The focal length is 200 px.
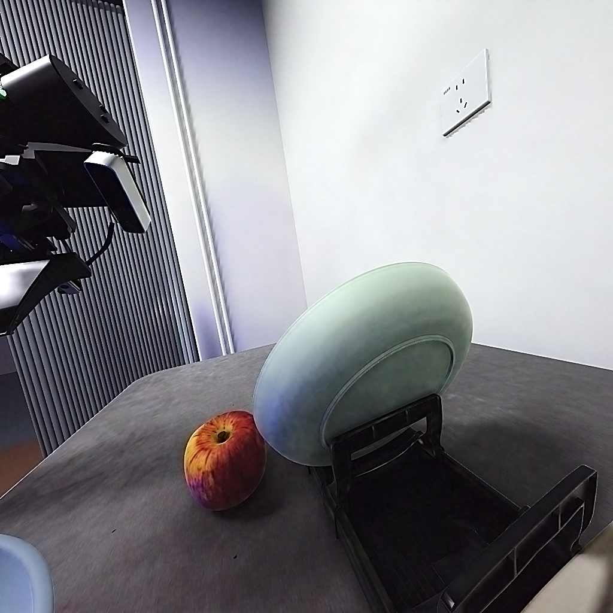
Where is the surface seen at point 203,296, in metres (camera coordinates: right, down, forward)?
(-0.625, -0.060, 1.218)

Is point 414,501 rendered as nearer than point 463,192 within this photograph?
Yes

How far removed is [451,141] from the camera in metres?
0.428

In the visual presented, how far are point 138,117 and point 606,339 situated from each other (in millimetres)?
2014

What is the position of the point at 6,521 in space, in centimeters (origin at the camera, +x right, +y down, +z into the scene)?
(-29.5, 21.2, 19.8)

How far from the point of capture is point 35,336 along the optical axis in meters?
1.060

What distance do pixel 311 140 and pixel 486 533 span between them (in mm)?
1278

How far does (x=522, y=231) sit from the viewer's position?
1.155 ft

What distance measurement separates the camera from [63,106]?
15.9cm

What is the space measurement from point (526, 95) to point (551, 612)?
0.580 metres

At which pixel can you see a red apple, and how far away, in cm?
(211, 481), 15.8 cm

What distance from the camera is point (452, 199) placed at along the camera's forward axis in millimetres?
445

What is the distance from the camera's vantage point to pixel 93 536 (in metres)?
0.173

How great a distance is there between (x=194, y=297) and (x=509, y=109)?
1360mm

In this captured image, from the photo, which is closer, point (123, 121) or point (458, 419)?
point (458, 419)

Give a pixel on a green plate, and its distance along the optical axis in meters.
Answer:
(332, 382), 0.110 meters

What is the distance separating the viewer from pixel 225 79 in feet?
3.949

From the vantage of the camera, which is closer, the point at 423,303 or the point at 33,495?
the point at 423,303

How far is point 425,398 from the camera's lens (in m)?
0.165
